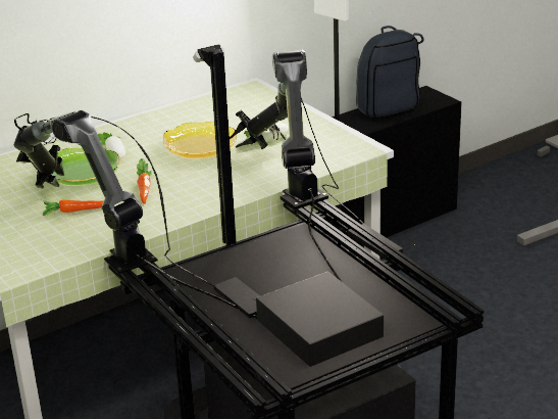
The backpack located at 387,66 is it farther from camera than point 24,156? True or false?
true
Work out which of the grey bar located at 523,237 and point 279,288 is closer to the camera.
point 279,288
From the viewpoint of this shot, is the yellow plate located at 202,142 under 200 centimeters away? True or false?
false
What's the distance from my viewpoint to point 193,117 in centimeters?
about 423 centimeters
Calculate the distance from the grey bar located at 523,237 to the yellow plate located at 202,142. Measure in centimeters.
about 152 centimeters
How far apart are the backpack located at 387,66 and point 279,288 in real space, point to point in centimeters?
about 160 centimeters
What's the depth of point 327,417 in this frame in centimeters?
about 309 centimeters
